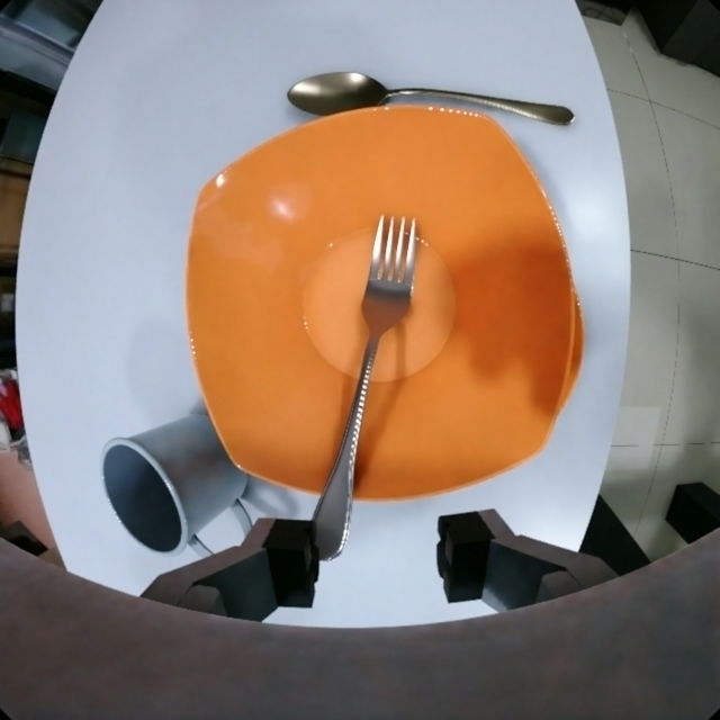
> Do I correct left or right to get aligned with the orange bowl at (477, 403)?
Right.
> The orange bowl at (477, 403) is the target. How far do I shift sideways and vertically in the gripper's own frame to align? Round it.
Right by 5 cm / up by 2 cm.
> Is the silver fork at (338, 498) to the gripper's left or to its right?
Left.
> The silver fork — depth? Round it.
~16 cm.
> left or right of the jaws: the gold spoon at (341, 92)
Left.
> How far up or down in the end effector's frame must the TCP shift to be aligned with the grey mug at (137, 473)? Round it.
Down by 5 cm.
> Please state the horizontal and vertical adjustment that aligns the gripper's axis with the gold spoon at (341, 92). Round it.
Left by 2 cm / up by 24 cm.
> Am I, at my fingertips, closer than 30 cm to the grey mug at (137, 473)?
Yes.
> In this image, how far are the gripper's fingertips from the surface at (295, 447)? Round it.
~11 cm.
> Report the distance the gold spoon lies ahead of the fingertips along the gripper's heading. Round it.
~13 cm.
